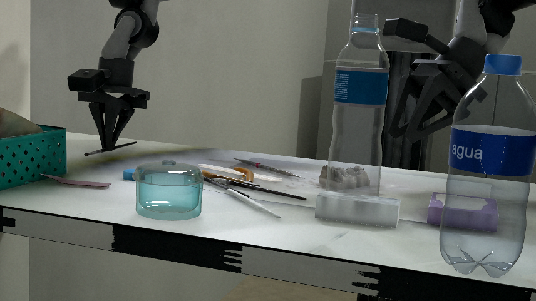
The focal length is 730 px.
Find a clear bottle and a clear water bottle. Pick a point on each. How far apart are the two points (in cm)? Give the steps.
Clear bottle: at (469, 228), depth ≈ 62.5 cm
Clear water bottle: at (355, 161), depth ≈ 83.4 cm
Gap across the image ≈ 8.5 cm
Depth gap = 83.4 − 62.5 = 20.9 cm
Distance = √(gap across the image² + depth gap²) = √(8.5² + 20.9²) = 22.6 cm
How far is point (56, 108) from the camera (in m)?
1.506
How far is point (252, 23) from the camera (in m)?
2.600
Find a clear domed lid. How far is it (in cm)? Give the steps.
Position in the image: (171, 178)
Edges: (133, 173), (201, 173)
Apparent size = 201 − 133 = 68 px
Real size ≈ 7.3 cm
Distance = focal length × real size ÷ apparent size = 730 × 7.3 ÷ 68 = 78.4 cm
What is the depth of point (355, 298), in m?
2.720
